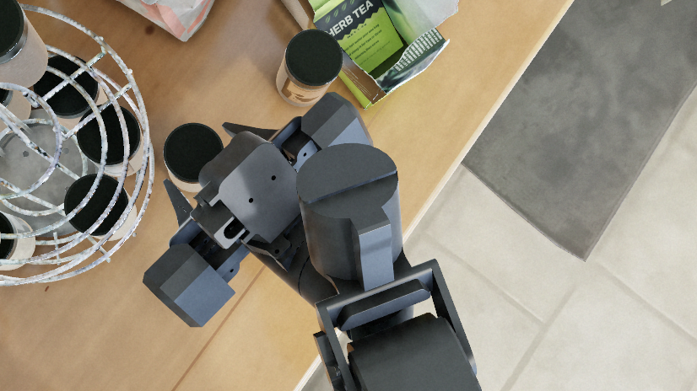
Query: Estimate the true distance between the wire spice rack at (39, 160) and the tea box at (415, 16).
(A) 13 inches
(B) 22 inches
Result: (A) 13 inches
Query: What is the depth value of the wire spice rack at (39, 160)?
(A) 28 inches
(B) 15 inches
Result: (A) 28 inches
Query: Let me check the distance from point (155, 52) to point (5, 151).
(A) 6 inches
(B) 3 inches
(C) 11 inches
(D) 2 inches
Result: (A) 6 inches
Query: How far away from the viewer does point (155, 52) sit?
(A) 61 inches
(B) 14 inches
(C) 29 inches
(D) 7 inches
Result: (C) 29 inches
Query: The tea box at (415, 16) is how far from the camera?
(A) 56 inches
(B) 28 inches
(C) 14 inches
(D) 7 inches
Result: (B) 28 inches
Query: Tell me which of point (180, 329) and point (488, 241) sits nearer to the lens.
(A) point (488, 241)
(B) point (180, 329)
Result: (B) point (180, 329)
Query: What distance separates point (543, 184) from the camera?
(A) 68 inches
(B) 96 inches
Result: (A) 68 inches
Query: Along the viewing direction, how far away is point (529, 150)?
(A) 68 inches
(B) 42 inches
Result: (A) 68 inches
